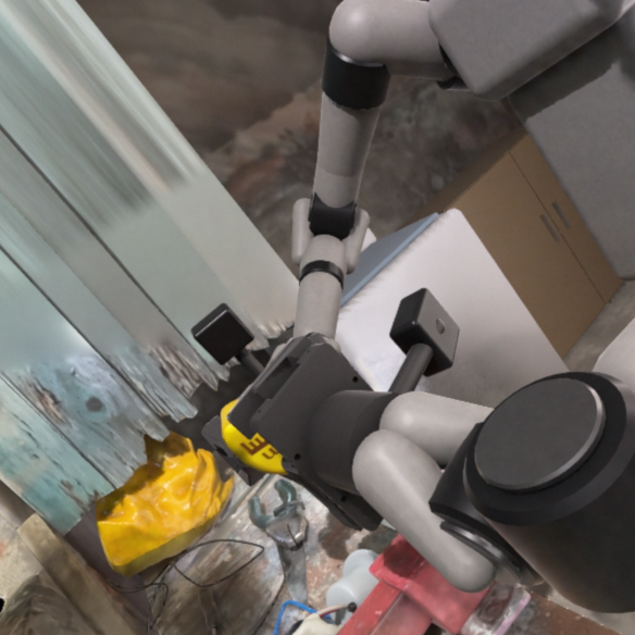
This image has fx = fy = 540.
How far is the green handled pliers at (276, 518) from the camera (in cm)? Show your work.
Actual size ~ 6.6 cm
Edges: (261, 528), (303, 502)
Apparent size = sqrt((303 - 261)**2 + (528 - 502)**2) = 49 px
Depth = focal length * actual size / apparent size = 540 * 6.6 / 49 = 72.7 cm
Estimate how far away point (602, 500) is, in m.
0.153
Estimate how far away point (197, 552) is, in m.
0.879
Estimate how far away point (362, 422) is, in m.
0.270
